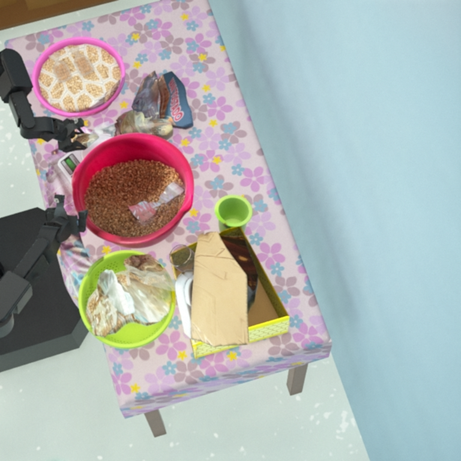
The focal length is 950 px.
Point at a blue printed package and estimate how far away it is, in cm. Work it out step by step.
Pixel: (175, 105)
Endpoints: (160, 103), (187, 98)
Size in the image = √((187 − 160)² + (103 − 98)²) = 27 px
Actual size ≈ 10.5 cm
Distance from the camera = focal length × actual size / size in the image = 950 × 10.5 / 27 = 369.4 cm
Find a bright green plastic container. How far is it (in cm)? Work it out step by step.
Pixel: (234, 207)
Endpoints: (215, 212), (252, 214)
Size in the image = √((252 − 215)² + (214 − 212)²) = 37 px
Actual size ≈ 12.7 cm
Distance from the camera = focal length × actual size / size in the image = 950 × 12.7 / 37 = 326.1 cm
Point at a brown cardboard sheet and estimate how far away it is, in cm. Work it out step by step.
Pixel: (221, 291)
Endpoints: (219, 236), (219, 346)
Size in the image = 346 − 236 = 110 px
Actual size ≈ 36.7 cm
Distance from the camera = focal length × actual size / size in the image = 950 × 36.7 / 110 = 317.0 cm
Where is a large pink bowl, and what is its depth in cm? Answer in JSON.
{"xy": [96, 159], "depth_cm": 337.7}
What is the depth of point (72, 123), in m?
3.368
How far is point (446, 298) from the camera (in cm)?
232.6
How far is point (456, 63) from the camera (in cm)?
185.3
